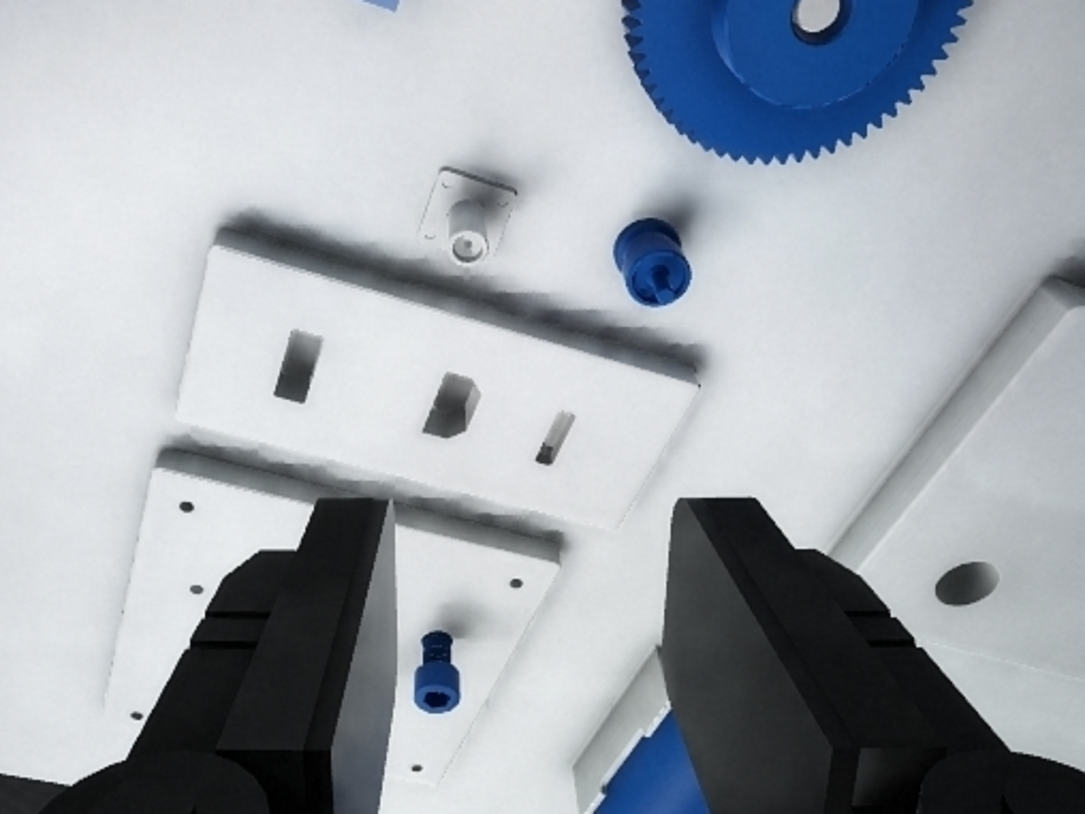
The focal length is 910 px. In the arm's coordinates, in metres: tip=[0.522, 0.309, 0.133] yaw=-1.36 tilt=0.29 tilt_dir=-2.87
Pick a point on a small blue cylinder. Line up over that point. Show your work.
Small blue cylinder: at (441, 697)
Spot straight below the gripper: (485, 143)
Gap right in the picture ≈ -0.010 m
Gap up in the picture ≈ -0.149 m
Picture right, in the arm's axes = (cos(yaw), sin(yaw)) = (cos(-1.36), sin(-1.36)) = (0.209, -0.978)
Picture up, in the arm's axes = (-sin(yaw), cos(yaw)) = (0.978, 0.209)
Move = gap right × picture right + gap up × picture up = -0.010 × (0.209, -0.978) + (-0.149) × (0.978, 0.209) = (-0.148, -0.021) m
Goal = tip + move = (0.522, 0.309) + (-0.148, -0.021) = (0.374, 0.288) m
Length of the move = √((-0.148)² + (-0.021)²) = 0.149 m
Lined up before the move (within 0.02 m)? 0.149 ≥ 0.02, so no
